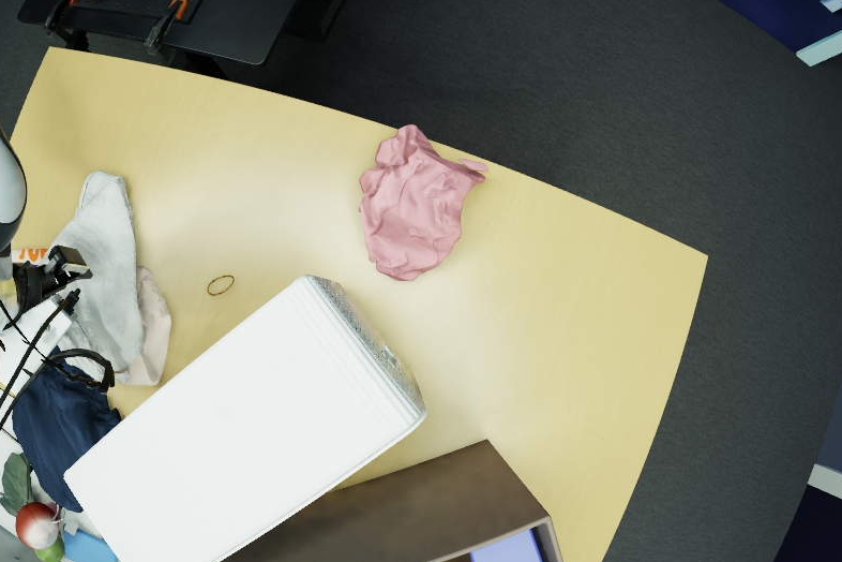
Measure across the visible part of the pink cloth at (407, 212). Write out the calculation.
Actual span ≈ 17.1 cm
Edge pixels: (376, 269), (439, 155)
Apparent span = √((439 - 376)² + (269 - 155)²) = 130 px
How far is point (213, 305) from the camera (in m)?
0.633
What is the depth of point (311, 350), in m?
0.389
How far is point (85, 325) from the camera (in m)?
0.550
